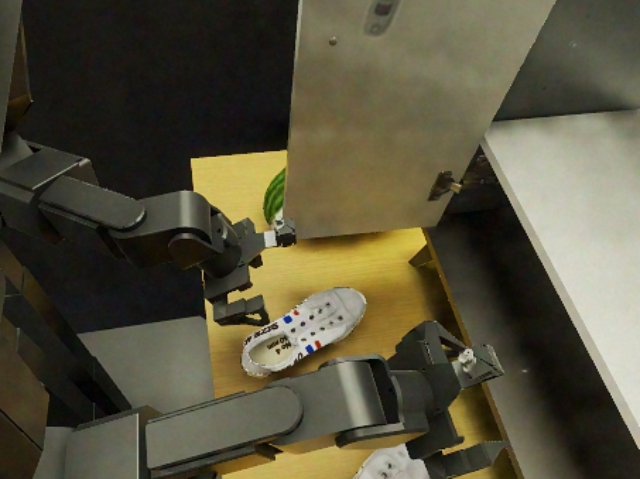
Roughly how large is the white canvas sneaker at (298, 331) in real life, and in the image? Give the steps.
Real size ≈ 24.2 cm
Edge pixels: (240, 360), (365, 299)
Size in the image = √((365 - 240)² + (360 - 299)²) = 139 px
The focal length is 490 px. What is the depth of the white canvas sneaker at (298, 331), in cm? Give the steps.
Depth = focal length × real size / size in the image = 490 × 24.2 / 139 = 85.3 cm
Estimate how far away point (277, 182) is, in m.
0.91
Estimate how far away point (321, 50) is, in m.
0.50
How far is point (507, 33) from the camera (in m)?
0.52
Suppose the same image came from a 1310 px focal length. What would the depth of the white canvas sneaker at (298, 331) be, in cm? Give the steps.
Depth = focal length × real size / size in the image = 1310 × 24.2 / 139 = 228.1 cm
